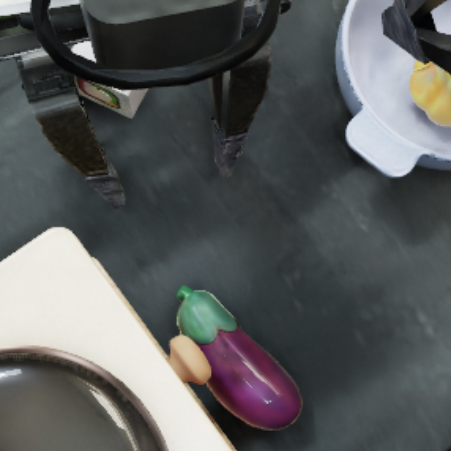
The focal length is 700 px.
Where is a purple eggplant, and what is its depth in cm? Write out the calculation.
Position in the image: (256, 388)
Edges: (178, 309), (290, 424)
Apparent size = √((290 − 178)² + (424 − 309)²) = 161 px
Real size ≈ 7.8 cm
Distance from the camera = focal length × real size / apparent size = 700 × 7.8 / 161 = 33.9 cm
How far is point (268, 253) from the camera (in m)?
0.386
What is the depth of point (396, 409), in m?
0.375
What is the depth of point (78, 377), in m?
0.249
